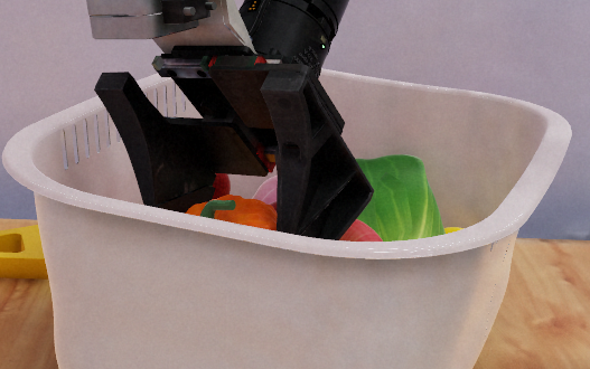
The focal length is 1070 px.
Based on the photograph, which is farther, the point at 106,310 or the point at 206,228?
the point at 106,310

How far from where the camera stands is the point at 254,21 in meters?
0.593

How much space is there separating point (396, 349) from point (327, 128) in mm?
117

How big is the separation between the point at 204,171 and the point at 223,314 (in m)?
0.129

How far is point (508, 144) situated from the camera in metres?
0.768

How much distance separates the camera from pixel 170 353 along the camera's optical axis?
55.9cm

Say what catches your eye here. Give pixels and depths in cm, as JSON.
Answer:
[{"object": "white plastic basket", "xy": [394, 311], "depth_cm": 51.2}]

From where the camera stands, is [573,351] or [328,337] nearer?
[328,337]

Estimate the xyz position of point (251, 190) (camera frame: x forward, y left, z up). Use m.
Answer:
(0.844, 0.034, -0.005)

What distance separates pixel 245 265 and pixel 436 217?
0.823ft

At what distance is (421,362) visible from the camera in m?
0.537

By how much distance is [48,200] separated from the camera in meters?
0.558

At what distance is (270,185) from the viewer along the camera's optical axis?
79.3 centimetres

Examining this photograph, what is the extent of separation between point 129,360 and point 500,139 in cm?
33.8

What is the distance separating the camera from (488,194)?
0.784m

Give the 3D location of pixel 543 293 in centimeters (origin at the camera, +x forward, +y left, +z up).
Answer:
(80.8, -19.0, -8.3)

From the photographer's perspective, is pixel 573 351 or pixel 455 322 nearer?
pixel 455 322

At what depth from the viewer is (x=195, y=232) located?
0.522 meters
